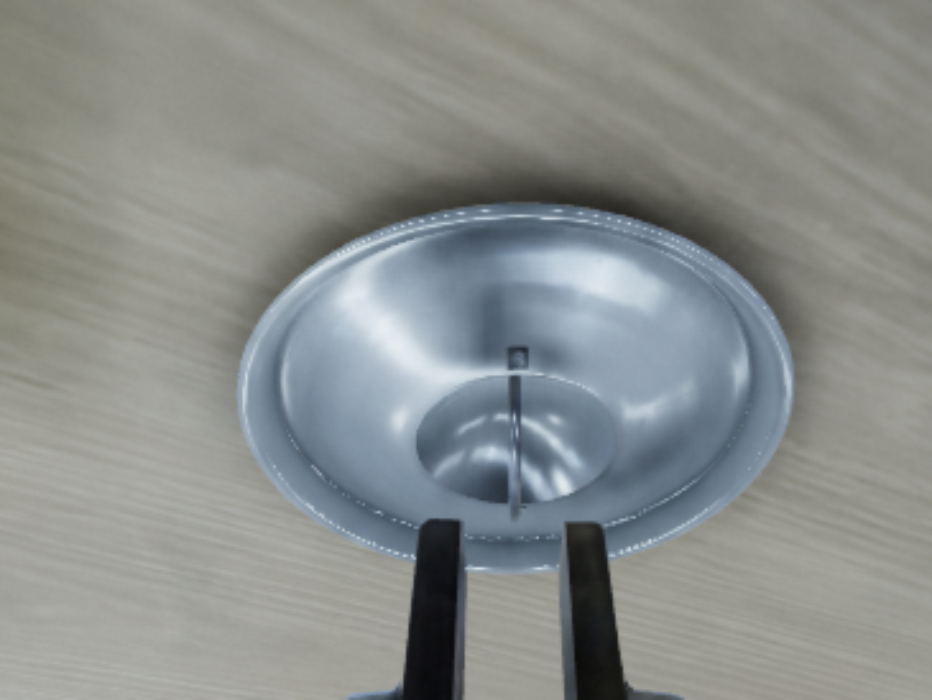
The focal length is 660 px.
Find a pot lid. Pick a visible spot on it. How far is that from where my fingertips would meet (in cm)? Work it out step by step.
Where the fingertips would meet: at (510, 550), depth ~ 11.7 cm
Pot lid: at (677, 366), depth ~ 13.8 cm
Ahead = object depth - fingertip depth = 13.8 - 11.7 = 2.1 cm
Right of the fingertips ~ 3.5 cm
Down from the fingertips ~ -3.1 cm
Straight-line distance = sqrt(ahead**2 + right**2 + down**2) = sqrt(2.1**2 + 3.5**2 + (-3.1)**2) = 5.1 cm
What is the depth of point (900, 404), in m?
0.16
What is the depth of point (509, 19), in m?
0.10
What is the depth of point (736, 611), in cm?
22.0
